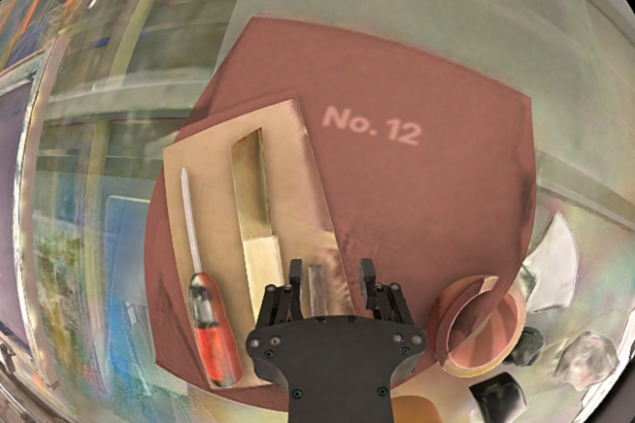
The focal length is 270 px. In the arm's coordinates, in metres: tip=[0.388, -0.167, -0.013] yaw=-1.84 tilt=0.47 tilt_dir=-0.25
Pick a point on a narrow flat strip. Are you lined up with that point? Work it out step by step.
Narrow flat strip: pixel (313, 276)
Spot straight below the gripper: (329, 258)
Gap right in the image ~ -0.015 m
Gap up in the image ~ -0.014 m
Image right, in the arm's axes = (cos(yaw), sin(yaw)) = (cos(-1.84), sin(-1.84)) = (-0.266, -0.964)
Image up, in the arm's axes = (-sin(yaw), cos(yaw)) = (0.964, -0.266)
Move = gap right * image right + gap up * image up = -0.015 * (-0.266, -0.964) + (-0.014) * (0.964, -0.266) = (-0.010, 0.018) m
New position = tip + move = (0.388, -0.167) + (-0.010, 0.018) = (0.378, -0.149) m
Length of the move = sqrt((-0.010)**2 + 0.018**2) = 0.021 m
Lined up (within 0.02 m)? 0.021 >= 0.02, so no
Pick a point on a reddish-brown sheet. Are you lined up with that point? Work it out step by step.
Reddish-brown sheet: pixel (417, 188)
Spot straight below the gripper: (329, 258)
Gap right in the image ~ 0.078 m
Gap up in the image ~ 0.059 m
Image right, in the arm's axes = (cos(yaw), sin(yaw)) = (cos(-1.84), sin(-1.84)) = (-0.266, -0.964)
Image up, in the arm's axes = (-sin(yaw), cos(yaw)) = (0.964, -0.266)
Move = gap right * image right + gap up * image up = 0.078 * (-0.266, -0.964) + 0.059 * (0.964, -0.266) = (0.036, -0.091) m
New position = tip + move = (0.388, -0.167) + (0.036, -0.091) = (0.424, -0.258) m
Length of the move = sqrt(0.036**2 + (-0.091)**2) = 0.098 m
Lined up (within 0.02 m)? 0.098 >= 0.02, so no
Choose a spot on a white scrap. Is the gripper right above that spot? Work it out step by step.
White scrap: pixel (551, 252)
Spot straight below the gripper: (329, 258)
Gap right in the image ~ 0.258 m
Gap up in the image ~ -0.005 m (measured parallel to the ground, though from here the point appears above the landing spot)
Image right, in the arm's axes = (cos(yaw), sin(yaw)) = (cos(-1.84), sin(-1.84)) = (-0.266, -0.964)
Image up, in the arm's axes = (-sin(yaw), cos(yaw)) = (0.964, -0.266)
Move = gap right * image right + gap up * image up = 0.258 * (-0.266, -0.964) + (-0.005) * (0.964, -0.266) = (-0.073, -0.247) m
New position = tip + move = (0.388, -0.167) + (-0.073, -0.247) = (0.315, -0.414) m
Length of the move = sqrt((-0.073)**2 + (-0.247)**2) = 0.258 m
Lined up (within 0.02 m)? 0.258 >= 0.02, so no
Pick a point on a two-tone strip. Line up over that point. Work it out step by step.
Two-tone strip: pixel (260, 260)
Spot straight below the gripper: (329, 258)
Gap right in the image ~ -0.059 m
Gap up in the image ~ -0.001 m
Image right, in the arm's axes = (cos(yaw), sin(yaw)) = (cos(-1.84), sin(-1.84)) = (-0.266, -0.964)
Image up, in the arm's axes = (-sin(yaw), cos(yaw)) = (0.964, -0.266)
Move = gap right * image right + gap up * image up = -0.059 * (-0.266, -0.964) + (-0.001) * (0.964, -0.266) = (0.015, 0.057) m
New position = tip + move = (0.388, -0.167) + (0.015, 0.057) = (0.403, -0.110) m
Length of the move = sqrt(0.015**2 + 0.057**2) = 0.059 m
Lined up already (within 0.02 m)? 0.059 >= 0.02, so no
